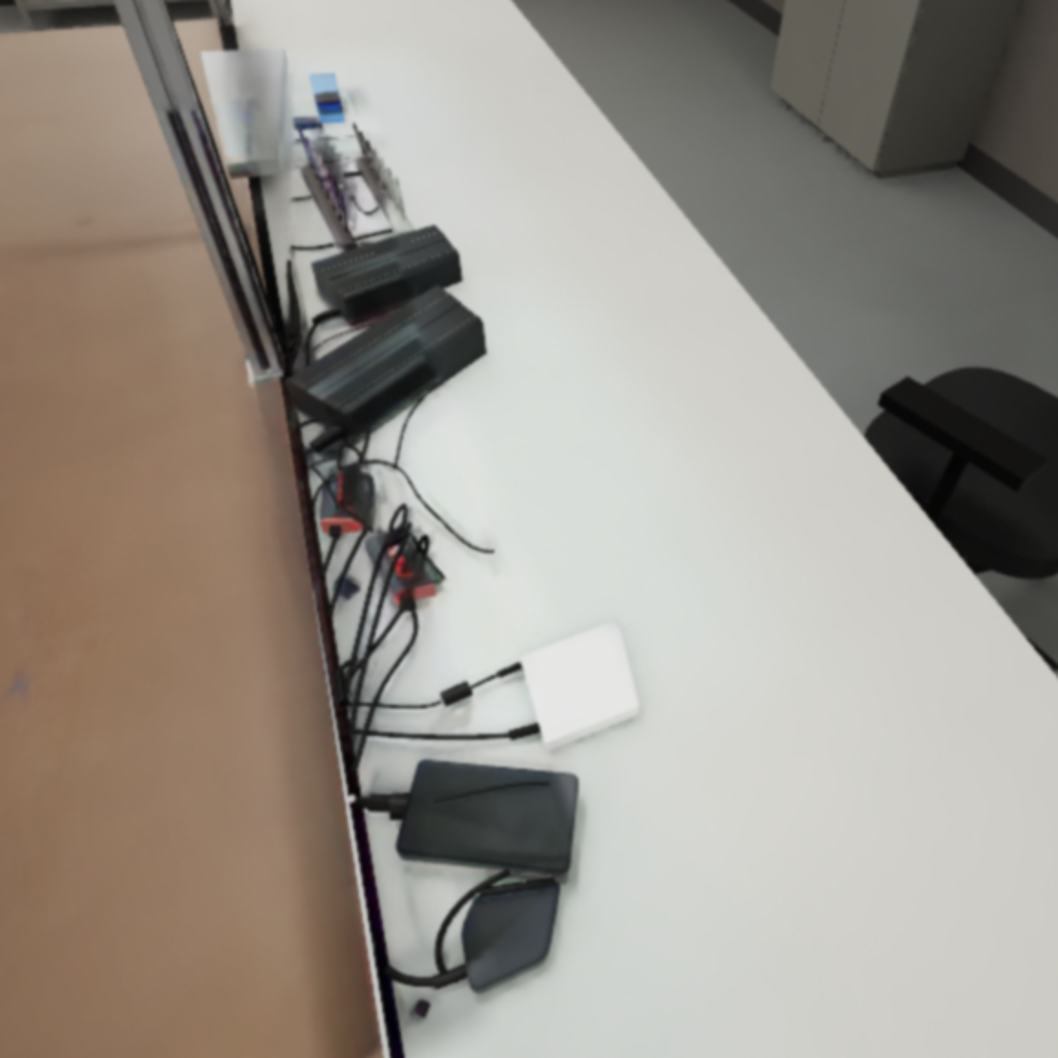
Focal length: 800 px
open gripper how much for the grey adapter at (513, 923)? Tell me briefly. The grey adapter at (513, 923): about 7.8 centimeters.
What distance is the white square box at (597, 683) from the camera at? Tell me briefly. Around 85.9 centimeters.
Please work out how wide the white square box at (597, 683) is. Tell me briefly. Roughly 11.4 centimeters.
